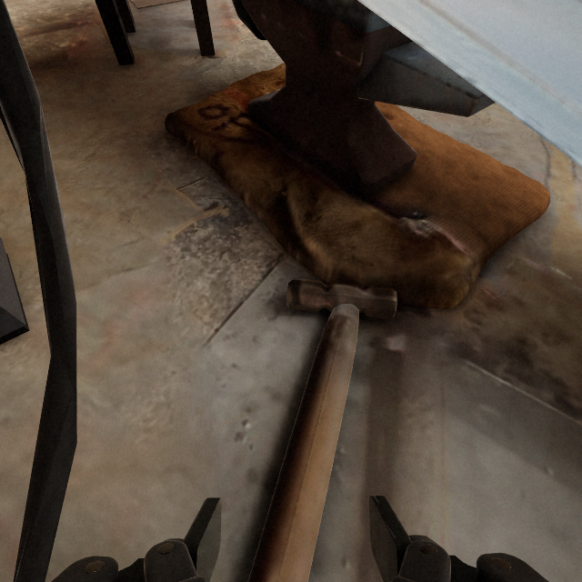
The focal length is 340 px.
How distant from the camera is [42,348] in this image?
12.51 inches

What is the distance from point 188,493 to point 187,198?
1.096ft

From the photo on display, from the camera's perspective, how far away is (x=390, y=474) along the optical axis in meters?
0.258

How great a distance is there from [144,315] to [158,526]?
18.2 cm

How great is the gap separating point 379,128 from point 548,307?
0.881 feet

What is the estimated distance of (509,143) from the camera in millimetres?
505

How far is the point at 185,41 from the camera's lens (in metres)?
0.722

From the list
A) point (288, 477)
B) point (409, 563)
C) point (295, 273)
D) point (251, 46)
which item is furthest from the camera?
point (251, 46)

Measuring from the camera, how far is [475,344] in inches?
12.56

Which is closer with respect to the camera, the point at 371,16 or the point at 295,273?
the point at 371,16

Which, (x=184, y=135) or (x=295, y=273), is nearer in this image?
(x=295, y=273)

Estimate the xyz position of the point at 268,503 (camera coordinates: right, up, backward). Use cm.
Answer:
(-1.6, -15.7, -24.7)

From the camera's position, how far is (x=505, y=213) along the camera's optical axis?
39.0cm

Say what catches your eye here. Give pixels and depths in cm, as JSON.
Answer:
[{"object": "club hammer", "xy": [292, 550], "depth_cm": 20.9}, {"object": "dark red stool", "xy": [117, 23], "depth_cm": 60.2}, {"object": "brown sack", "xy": [436, 244], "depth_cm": 34.5}]

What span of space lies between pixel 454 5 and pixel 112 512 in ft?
1.517

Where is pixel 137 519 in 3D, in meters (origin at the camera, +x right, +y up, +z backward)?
(-0.111, -0.165, -0.242)

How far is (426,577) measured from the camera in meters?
0.089

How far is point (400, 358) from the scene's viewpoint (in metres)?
0.311
